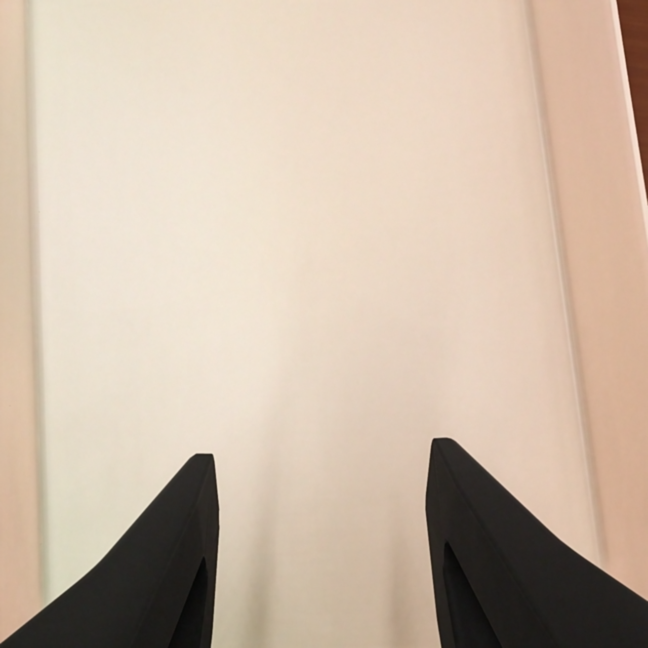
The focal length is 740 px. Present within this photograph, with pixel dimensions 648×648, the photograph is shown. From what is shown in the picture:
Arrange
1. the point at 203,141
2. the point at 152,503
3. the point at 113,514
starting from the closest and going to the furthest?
the point at 152,503 < the point at 113,514 < the point at 203,141

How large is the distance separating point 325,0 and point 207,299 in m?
0.107

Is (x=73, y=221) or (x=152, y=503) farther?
(x=73, y=221)

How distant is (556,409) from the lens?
0.232m

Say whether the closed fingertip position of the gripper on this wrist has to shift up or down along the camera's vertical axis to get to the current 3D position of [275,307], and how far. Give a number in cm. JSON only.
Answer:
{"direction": "up", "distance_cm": 2.8}

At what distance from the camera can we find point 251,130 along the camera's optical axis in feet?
0.769

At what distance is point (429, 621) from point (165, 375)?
105 millimetres

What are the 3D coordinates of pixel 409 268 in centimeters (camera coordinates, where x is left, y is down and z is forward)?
(-2.7, -1.7, 23.3)

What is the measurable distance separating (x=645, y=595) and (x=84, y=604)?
0.185m

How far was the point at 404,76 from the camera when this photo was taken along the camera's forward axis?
244 mm

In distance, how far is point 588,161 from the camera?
0.735 feet

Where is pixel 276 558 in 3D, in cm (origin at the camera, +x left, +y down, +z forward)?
(1.4, 6.8, 21.5)

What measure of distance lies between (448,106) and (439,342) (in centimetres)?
7.8

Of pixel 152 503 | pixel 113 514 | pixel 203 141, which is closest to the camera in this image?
pixel 152 503

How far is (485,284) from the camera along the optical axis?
0.236 m

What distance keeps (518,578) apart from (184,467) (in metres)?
0.051

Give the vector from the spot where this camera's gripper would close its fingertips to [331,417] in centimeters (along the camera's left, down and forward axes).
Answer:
(-0.3, 0.5, 11.1)

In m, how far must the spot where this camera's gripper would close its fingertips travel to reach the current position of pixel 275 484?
0.109

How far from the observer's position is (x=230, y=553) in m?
0.214

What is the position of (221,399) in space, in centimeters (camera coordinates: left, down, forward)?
(3.0, 2.2, 22.0)

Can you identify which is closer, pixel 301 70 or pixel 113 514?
pixel 113 514

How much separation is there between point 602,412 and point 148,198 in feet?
0.497

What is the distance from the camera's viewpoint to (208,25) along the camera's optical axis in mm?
238

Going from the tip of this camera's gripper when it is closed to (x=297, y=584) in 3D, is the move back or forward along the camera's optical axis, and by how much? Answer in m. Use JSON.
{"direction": "forward", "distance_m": 0.102}

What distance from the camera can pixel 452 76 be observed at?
0.806 ft

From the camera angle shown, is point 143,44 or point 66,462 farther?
point 143,44

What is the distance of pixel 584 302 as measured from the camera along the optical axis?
0.752ft
